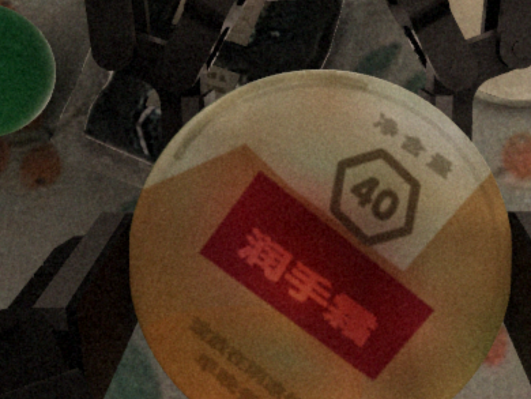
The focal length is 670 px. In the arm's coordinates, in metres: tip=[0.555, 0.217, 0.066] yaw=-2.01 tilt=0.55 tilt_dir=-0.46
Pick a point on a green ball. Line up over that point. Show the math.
Green ball: at (10, 68)
Spot straight below the gripper: (318, 259)
Offset right in the image ≈ -0.132 m
Offset up in the image ≈ 0.083 m
Image right, in the arm's axes = (cos(yaw), sin(yaw)) = (cos(-2.01), sin(-2.01)) = (-0.425, -0.905)
Image up, in the arm's axes = (-sin(yaw), cos(yaw)) = (0.905, -0.425)
Move = offset right × image right + offset up × image up = -0.132 × (-0.425, -0.905) + 0.083 × (0.905, -0.425) = (0.131, 0.084) m
Goal = tip + move = (0.555, 0.217) + (0.131, 0.084) = (0.686, 0.301) m
Length of the move = √(0.131² + 0.084²) = 0.156 m
Lined up before the move (within 0.02 m)? 0.156 ≥ 0.02, so no
